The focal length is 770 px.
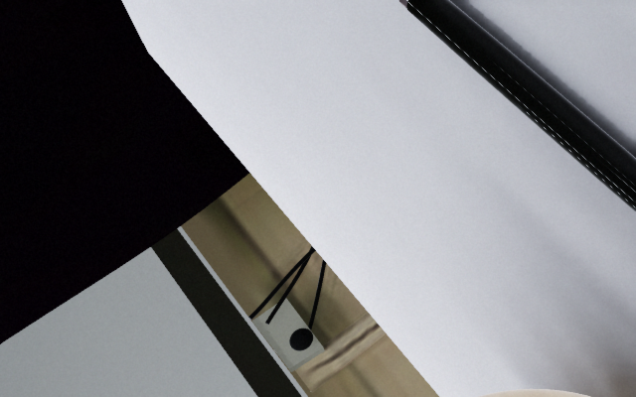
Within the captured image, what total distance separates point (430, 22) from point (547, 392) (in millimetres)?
102

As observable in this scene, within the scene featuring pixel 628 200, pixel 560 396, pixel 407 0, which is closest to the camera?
pixel 628 200

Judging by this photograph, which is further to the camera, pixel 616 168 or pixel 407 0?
pixel 407 0

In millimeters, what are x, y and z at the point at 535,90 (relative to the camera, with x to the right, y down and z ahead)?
(39, -19, 137)

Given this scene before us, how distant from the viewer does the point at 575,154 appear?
0.134 metres

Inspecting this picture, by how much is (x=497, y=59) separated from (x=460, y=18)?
0.038 ft

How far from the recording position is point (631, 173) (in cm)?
12.8

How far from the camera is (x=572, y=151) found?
0.439ft

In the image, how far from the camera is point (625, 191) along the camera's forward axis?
128 mm

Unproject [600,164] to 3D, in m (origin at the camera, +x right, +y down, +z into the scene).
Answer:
(0.048, -0.006, 0.130)

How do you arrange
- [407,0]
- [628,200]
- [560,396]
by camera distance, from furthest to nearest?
[560,396] → [407,0] → [628,200]

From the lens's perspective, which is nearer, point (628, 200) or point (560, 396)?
point (628, 200)

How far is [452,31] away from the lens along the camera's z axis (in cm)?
14.6

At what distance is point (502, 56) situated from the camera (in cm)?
14.1

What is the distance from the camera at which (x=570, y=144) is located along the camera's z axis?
133 mm

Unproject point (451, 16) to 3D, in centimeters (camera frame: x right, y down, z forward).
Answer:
(2.6, -3.5, 14.7)

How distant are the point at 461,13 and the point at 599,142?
0.037 meters

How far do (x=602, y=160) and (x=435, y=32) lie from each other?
0.041 meters

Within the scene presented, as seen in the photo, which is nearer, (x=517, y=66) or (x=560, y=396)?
(x=517, y=66)

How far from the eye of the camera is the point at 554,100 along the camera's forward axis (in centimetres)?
13.5

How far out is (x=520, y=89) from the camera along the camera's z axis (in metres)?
0.138

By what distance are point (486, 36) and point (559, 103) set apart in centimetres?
2.0
